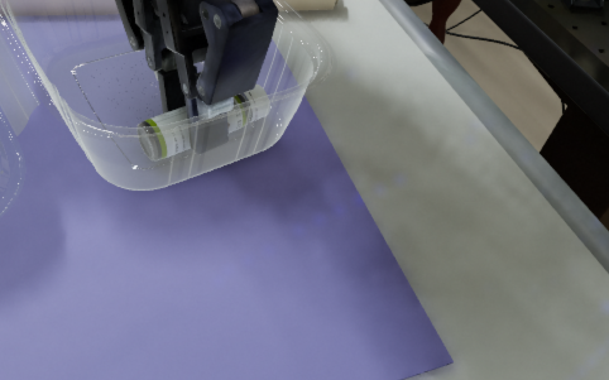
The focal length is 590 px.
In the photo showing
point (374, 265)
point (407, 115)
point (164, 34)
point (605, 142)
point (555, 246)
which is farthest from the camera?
point (605, 142)

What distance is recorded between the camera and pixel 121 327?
0.882ft

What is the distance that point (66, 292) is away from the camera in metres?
0.277

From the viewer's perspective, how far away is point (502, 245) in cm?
33.6

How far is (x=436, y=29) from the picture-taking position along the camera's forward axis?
0.661 meters

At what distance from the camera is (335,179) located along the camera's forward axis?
34.9cm

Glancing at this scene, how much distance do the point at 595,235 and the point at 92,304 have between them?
28.6 cm

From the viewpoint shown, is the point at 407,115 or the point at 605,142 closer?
the point at 407,115

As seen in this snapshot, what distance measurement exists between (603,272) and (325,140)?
17.8 centimetres

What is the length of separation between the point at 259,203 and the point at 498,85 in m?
1.522

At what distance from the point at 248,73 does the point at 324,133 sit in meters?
0.102

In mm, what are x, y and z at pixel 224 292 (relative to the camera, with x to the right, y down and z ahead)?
(-39, 50, 288)

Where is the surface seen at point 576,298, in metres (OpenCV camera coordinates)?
(0.146, 0.058, 0.318)

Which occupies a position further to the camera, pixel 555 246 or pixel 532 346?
pixel 555 246

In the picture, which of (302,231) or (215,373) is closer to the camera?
(215,373)

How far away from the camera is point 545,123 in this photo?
5.276 feet

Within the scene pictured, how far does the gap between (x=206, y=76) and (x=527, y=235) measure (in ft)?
0.672

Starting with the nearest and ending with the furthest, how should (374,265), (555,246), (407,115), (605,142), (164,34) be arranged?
(164,34) → (374,265) → (555,246) → (407,115) → (605,142)

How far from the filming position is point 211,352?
26.7 cm

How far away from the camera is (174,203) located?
1.052 ft

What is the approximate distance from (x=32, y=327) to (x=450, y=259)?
21.1 cm

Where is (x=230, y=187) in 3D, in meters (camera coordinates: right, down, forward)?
(-0.042, -0.001, 0.334)

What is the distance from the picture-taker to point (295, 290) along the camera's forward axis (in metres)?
0.294
